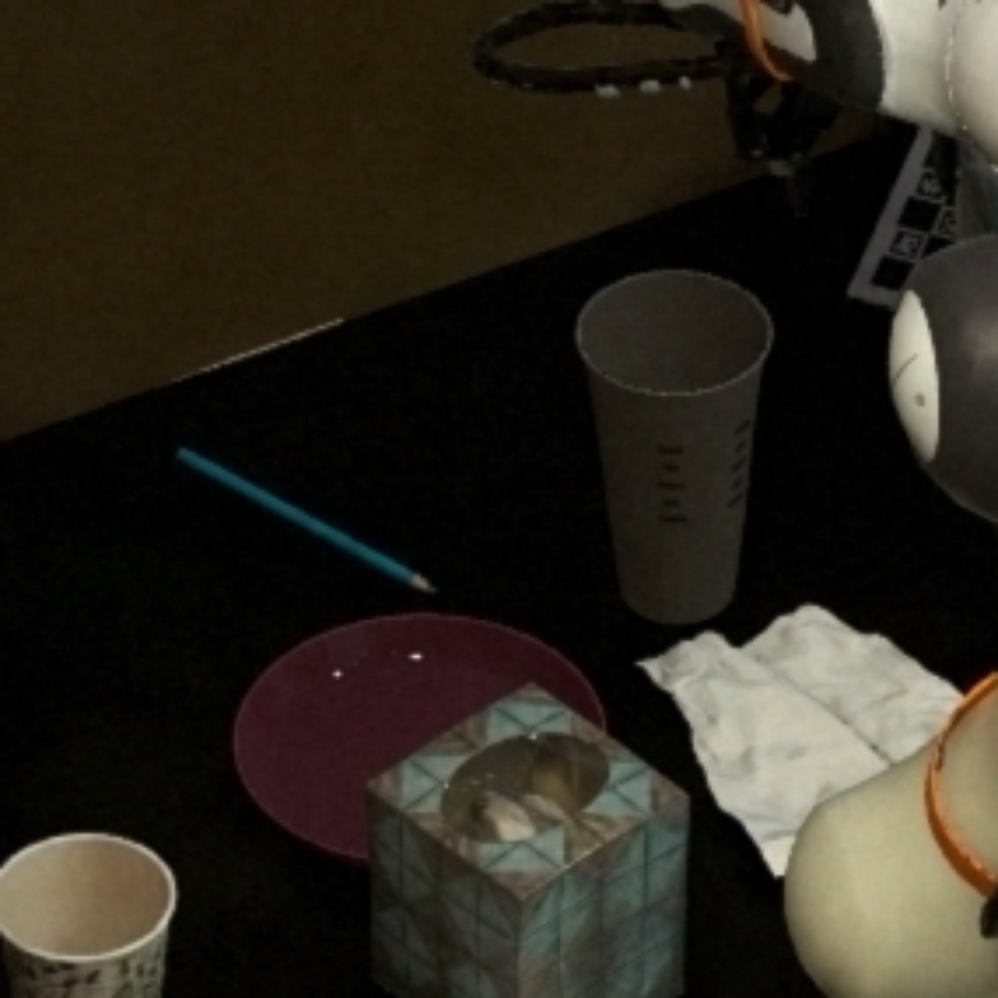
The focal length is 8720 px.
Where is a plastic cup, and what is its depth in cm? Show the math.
Location: (674, 432)
Edges: (632, 609), (683, 269)
Size in the image = √((683 − 632)² + (609 − 269)²) = 344 px
True size ≈ 18.2 cm
Depth = focal length × true size ÷ size in the image = 8720 × 18.2 ÷ 344 = 461.3 cm
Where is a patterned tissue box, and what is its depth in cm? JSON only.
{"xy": [523, 964], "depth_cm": 416.6}
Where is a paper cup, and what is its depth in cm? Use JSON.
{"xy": [57, 919], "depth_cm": 420.7}
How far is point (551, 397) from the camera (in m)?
4.618
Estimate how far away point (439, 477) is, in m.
4.566
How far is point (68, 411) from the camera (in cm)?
459.9
